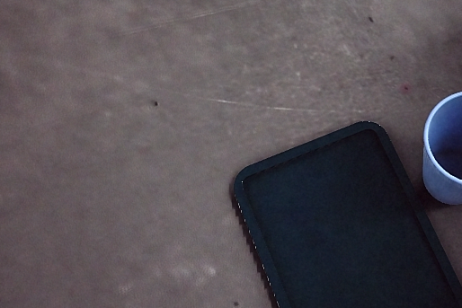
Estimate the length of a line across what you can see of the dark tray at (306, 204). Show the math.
Actual size ≈ 16.1 cm
Opposite edges: (279, 307), (441, 243)
Size in the image = √((441 − 279)² + (307 − 243)²) = 174 px
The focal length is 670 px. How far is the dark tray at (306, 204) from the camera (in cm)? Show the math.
Distance from the camera = focal length × actual size ÷ size in the image = 670 × 16.1 ÷ 174 = 62.0 cm
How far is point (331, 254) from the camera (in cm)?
62.9
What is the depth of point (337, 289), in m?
0.619
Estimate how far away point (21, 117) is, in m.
0.698
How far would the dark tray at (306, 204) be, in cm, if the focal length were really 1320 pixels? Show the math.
Distance from the camera = focal length × actual size ÷ size in the image = 1320 × 16.1 ÷ 174 = 122.1 cm
